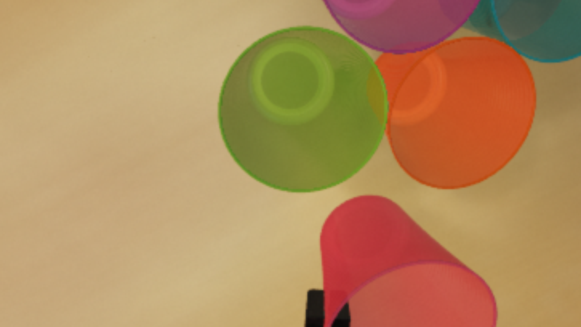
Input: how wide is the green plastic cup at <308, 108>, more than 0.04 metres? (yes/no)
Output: yes
